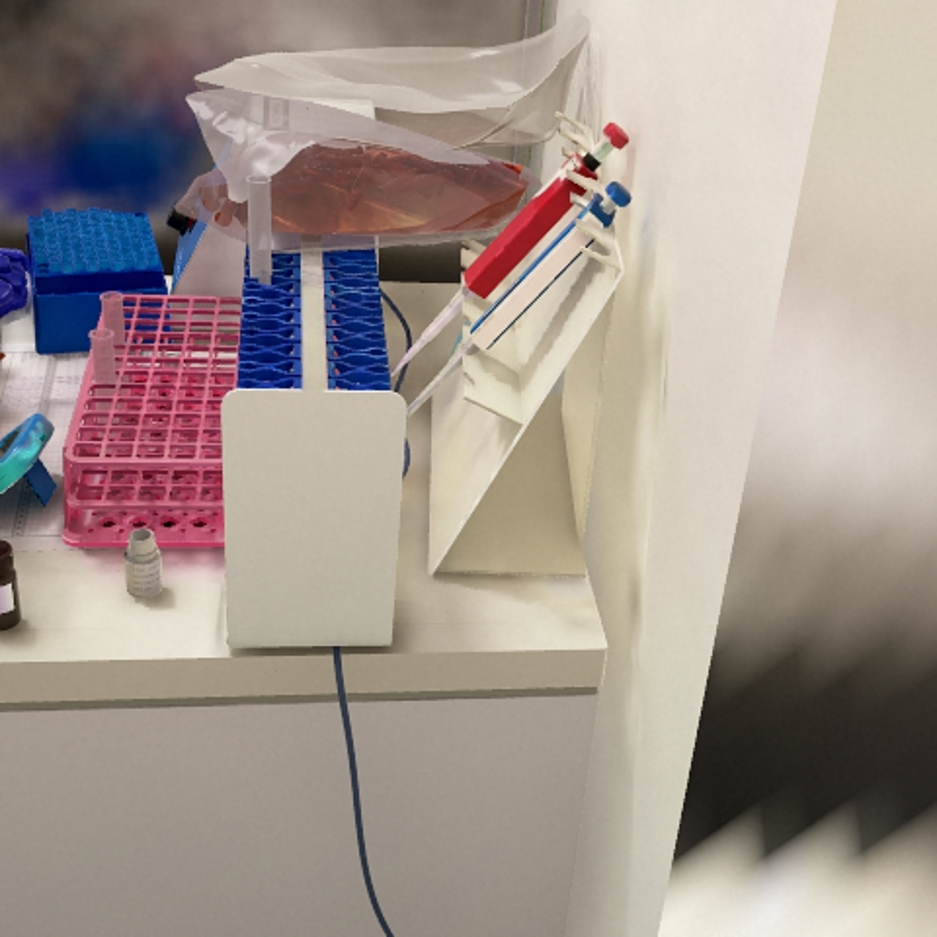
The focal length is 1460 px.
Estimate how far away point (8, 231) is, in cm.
133.1
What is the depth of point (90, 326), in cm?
116.7
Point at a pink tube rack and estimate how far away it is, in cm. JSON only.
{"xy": [88, 459], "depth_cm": 92.0}
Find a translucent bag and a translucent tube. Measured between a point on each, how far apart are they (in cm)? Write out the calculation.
Translucent bag: pixel (422, 114), depth ≈ 102.4 cm
Translucent tube: pixel (104, 334), depth ≈ 100.1 cm
Gap across the image ≈ 26.8 cm
Depth gap = 102.4 − 100.1 = 2.3 cm
Straight-line distance = √(gap across the image² + depth gap²) = √(26.8² + 2.3²) = 26.9 cm
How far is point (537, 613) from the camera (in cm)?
94.0
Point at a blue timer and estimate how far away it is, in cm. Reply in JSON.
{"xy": [18, 448], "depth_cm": 95.4}
